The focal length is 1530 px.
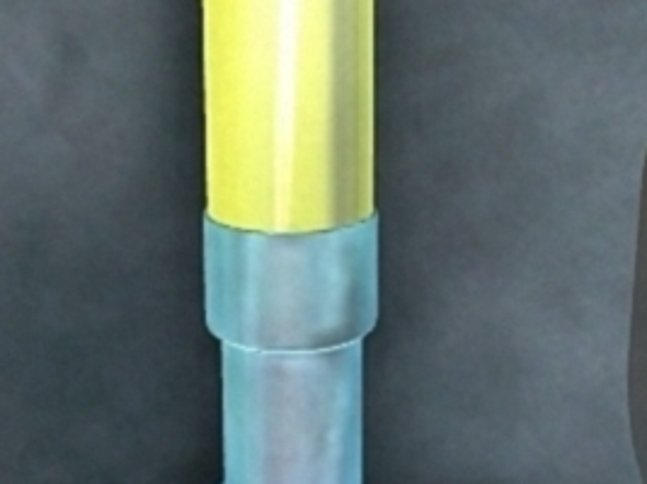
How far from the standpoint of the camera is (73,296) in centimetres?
18.7

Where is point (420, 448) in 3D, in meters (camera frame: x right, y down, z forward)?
(0.012, 0.026, 0.190)

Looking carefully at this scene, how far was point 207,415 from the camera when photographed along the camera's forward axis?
190 mm

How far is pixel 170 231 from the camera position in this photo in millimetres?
184

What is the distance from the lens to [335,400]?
0.166 metres

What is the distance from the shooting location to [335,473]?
169 mm

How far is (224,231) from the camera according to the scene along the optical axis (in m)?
0.161

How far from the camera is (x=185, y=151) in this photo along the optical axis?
0.594 feet

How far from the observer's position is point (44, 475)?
0.633ft

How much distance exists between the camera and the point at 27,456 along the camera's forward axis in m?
0.192
